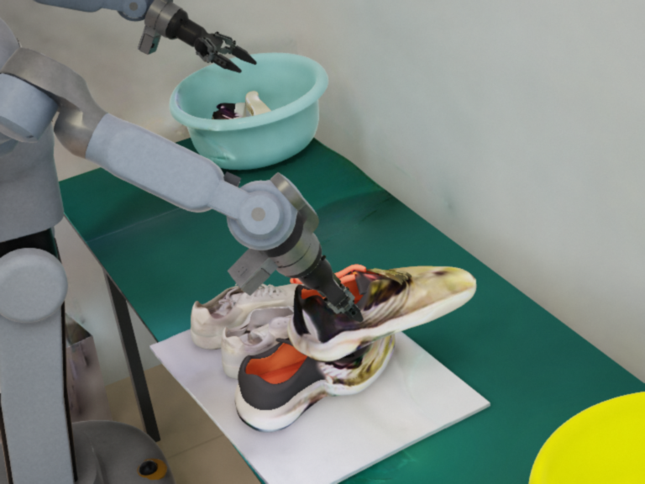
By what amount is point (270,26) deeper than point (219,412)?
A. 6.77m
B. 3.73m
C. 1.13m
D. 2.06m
C
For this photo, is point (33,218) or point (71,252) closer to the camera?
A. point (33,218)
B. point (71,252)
A
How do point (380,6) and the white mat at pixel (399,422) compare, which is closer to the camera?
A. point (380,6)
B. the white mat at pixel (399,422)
B
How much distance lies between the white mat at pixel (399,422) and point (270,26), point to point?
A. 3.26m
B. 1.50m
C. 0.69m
B
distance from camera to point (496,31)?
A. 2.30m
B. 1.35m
A
